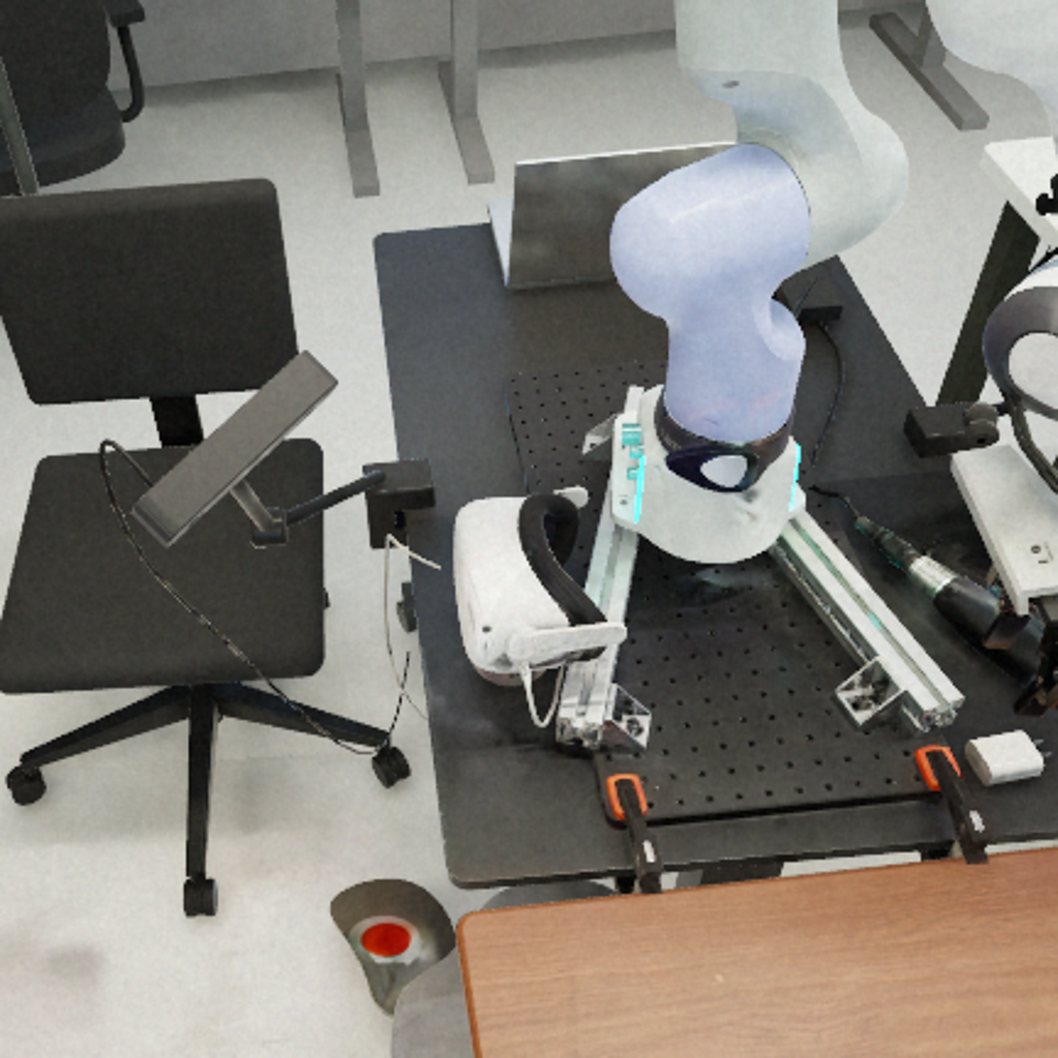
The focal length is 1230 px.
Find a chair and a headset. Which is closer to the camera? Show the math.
Chair: at (170, 309), depth ≈ 170.4 cm
Headset: at (503, 630), depth ≈ 103.0 cm
Comparison: 103.0 < 170.4
Closer: headset
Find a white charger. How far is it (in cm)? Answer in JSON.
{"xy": [1015, 748], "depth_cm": 104.6}
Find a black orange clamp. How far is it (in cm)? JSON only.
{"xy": [628, 784], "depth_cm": 104.3}
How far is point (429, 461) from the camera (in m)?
1.343
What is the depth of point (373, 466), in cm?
134.2
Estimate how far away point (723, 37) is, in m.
0.855
